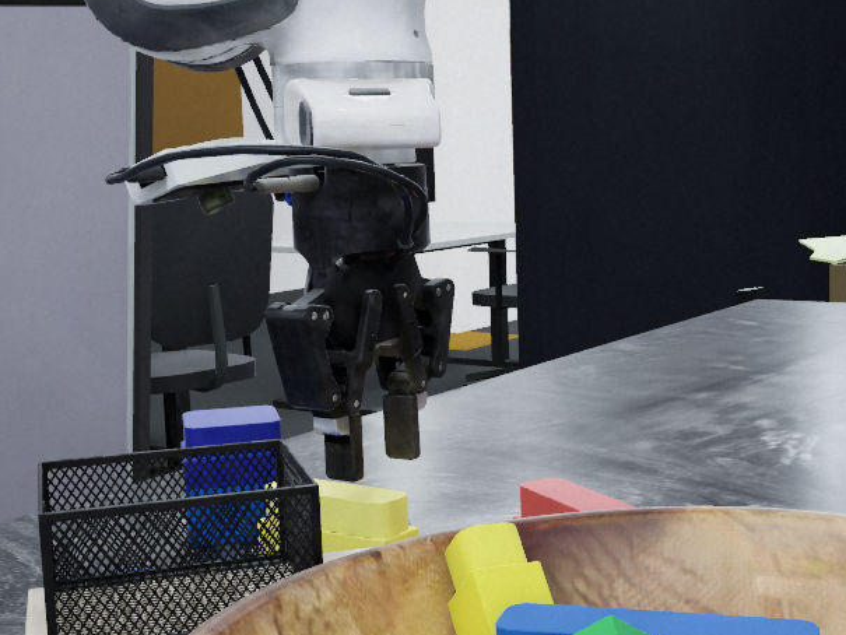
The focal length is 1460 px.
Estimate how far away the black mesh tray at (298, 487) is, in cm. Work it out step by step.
True size ~ 10.8 cm
Opposite edges: (42, 561), (321, 535)
Size in pixels = sqrt((321 - 42)**2 + (561 - 535)**2) = 280 px
Distance = focal length * true size / size in pixels = 1460 * 10.8 / 280 = 56.3 cm
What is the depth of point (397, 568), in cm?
61.0
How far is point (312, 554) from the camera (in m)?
0.63
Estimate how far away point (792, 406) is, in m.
1.35
